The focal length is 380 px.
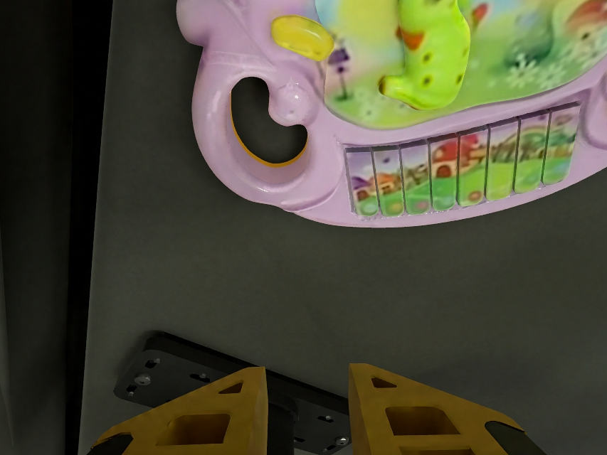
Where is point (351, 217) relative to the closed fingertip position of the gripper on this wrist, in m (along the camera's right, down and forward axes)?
(0.022, -0.042, 0.091)

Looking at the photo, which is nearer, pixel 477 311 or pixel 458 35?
pixel 458 35

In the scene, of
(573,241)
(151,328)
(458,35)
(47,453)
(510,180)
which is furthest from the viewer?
(47,453)

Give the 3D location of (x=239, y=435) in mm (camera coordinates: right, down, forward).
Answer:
(-11, 34, 62)

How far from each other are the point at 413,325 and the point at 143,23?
0.763 feet

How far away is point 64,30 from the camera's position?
221 millimetres

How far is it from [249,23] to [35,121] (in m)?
0.164

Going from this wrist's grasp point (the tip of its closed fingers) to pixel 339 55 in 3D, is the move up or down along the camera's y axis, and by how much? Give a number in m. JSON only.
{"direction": "up", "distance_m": 0.095}

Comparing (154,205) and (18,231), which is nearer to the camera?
(154,205)

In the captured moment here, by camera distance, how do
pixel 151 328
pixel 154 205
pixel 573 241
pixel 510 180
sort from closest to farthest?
pixel 510 180 → pixel 154 205 → pixel 573 241 → pixel 151 328

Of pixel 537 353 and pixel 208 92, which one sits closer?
pixel 208 92

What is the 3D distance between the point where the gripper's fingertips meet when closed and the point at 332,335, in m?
0.178

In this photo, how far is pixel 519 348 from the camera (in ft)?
0.929

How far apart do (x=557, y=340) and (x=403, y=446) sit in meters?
0.284

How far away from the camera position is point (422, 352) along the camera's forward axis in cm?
28.2

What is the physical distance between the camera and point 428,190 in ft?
0.567

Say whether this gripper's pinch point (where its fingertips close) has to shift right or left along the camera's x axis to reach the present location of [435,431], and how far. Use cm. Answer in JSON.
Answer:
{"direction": "right", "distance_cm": 2.4}

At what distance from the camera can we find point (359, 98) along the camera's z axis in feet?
0.454

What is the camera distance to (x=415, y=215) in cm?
18.6

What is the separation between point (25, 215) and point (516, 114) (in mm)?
273

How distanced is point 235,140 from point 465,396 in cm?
29.2

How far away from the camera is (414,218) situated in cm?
18.7

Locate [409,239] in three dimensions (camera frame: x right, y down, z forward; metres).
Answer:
(0.061, 0.007, 0.217)

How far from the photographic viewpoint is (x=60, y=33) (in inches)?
8.52

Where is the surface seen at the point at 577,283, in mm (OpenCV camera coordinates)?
(175, 36, 243)

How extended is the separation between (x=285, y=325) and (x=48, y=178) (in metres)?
0.185

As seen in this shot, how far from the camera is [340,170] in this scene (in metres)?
0.163
